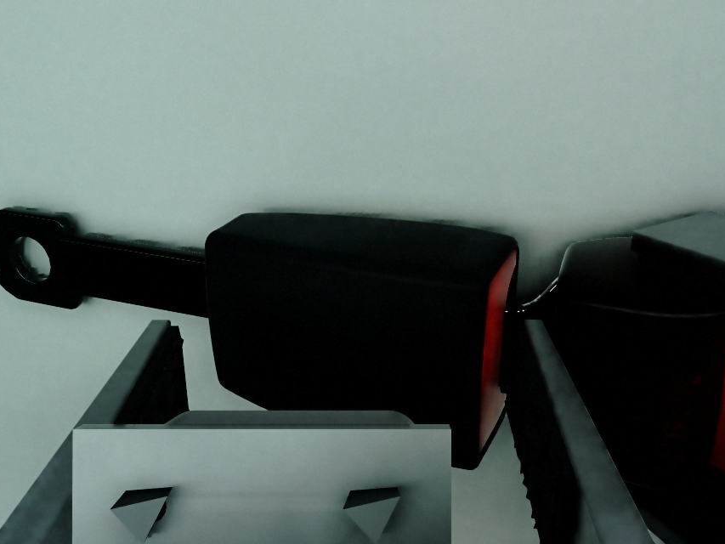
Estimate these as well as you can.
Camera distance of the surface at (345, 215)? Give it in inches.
7
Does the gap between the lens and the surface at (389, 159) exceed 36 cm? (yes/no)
no
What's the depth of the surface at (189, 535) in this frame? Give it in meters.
0.06
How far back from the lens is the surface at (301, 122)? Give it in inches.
8
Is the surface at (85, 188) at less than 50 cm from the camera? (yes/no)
yes
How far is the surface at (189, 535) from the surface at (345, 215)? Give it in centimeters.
14
